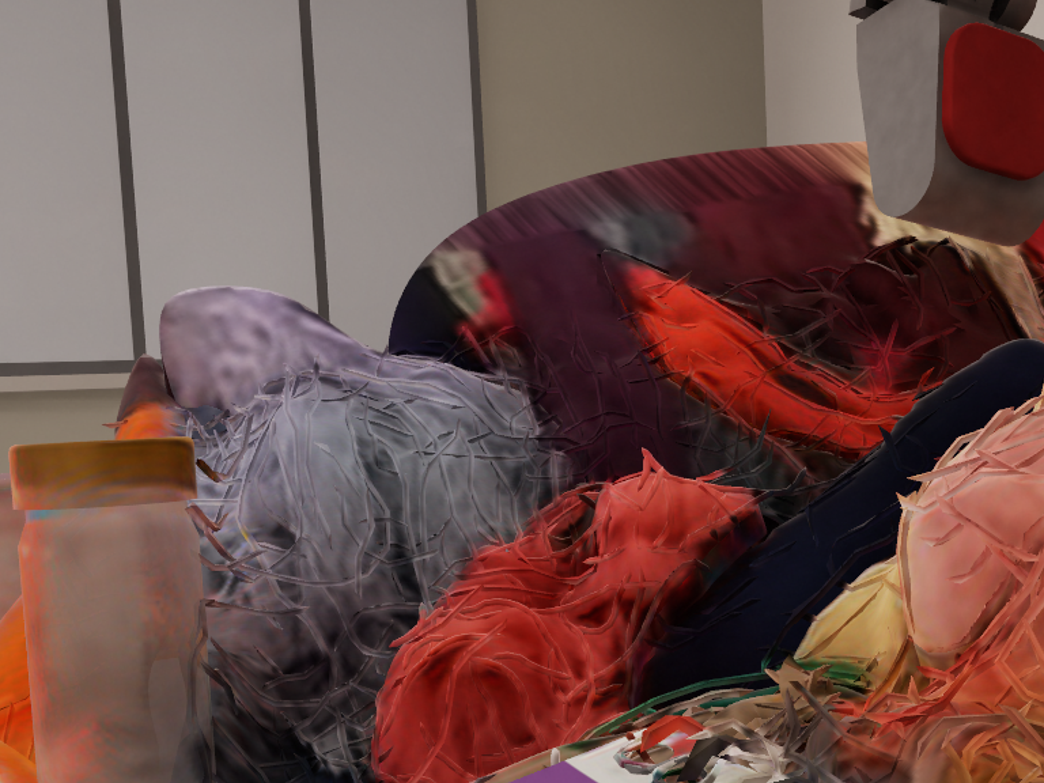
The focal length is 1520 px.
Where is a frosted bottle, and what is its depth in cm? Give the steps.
Pixel: (110, 634)
Edges: (31, 713), (210, 700)
Apparent span = sqrt((210 - 31)^2 + (713 - 700)^2) = 179 px
True span: about 5.5 cm
Distance from the camera = focal length * true span / apparent span = 1520 * 5.5 / 179 = 46.7 cm
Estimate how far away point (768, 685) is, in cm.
51.9
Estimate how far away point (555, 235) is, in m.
0.681
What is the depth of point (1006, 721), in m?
0.320
